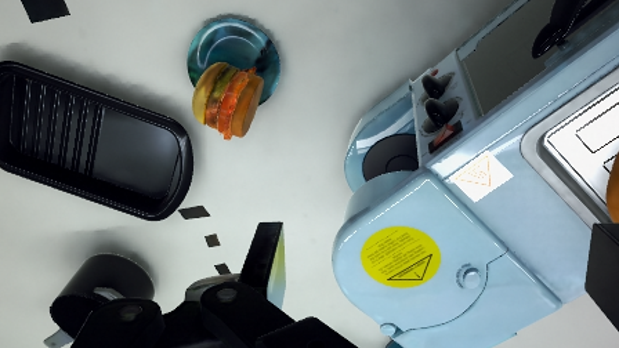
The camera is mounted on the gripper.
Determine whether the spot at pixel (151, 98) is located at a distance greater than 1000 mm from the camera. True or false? false
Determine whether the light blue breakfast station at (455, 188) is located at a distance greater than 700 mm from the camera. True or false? false
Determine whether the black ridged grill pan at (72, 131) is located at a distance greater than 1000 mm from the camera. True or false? false
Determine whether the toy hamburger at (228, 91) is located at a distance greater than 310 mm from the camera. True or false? true
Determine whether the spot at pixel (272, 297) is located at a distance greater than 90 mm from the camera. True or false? true
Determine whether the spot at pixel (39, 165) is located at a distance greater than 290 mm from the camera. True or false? true
